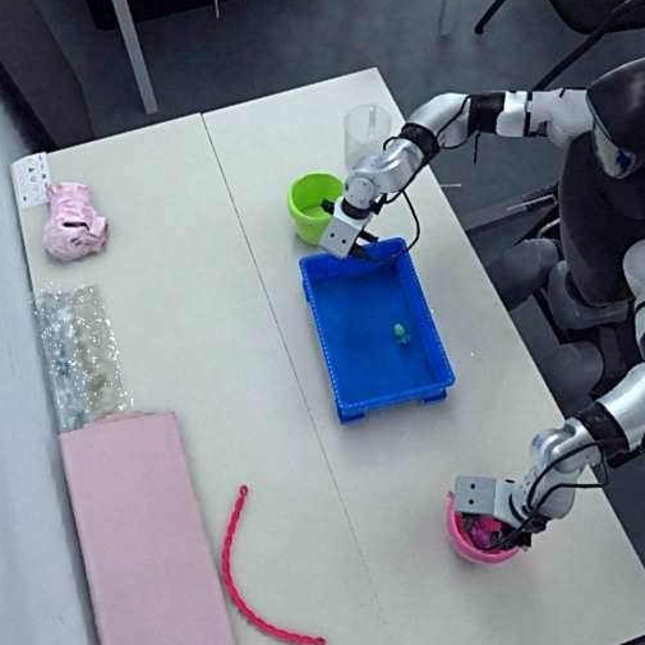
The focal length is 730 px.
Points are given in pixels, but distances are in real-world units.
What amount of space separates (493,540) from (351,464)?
29.2 centimetres

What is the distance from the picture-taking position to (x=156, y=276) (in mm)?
1376

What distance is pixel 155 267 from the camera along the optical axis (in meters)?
1.385

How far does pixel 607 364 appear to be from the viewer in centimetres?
131.2

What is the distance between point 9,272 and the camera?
127.7 centimetres

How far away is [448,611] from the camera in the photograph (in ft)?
3.641

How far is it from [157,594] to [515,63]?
227.7 cm

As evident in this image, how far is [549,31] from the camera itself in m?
2.731

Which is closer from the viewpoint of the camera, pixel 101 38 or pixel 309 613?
pixel 309 613

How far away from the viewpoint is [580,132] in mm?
1067

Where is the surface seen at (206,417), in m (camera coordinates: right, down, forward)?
(-0.199, 0.161, 1.249)

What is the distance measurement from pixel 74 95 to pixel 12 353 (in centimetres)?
151.9

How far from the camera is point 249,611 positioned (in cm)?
110.5

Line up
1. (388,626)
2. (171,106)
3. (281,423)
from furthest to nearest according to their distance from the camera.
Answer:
(171,106)
(281,423)
(388,626)

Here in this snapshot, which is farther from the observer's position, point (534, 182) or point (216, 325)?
point (534, 182)

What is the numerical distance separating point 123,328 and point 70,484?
31.3 centimetres

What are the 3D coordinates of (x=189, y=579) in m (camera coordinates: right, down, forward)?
(-0.198, 0.383, 1.096)
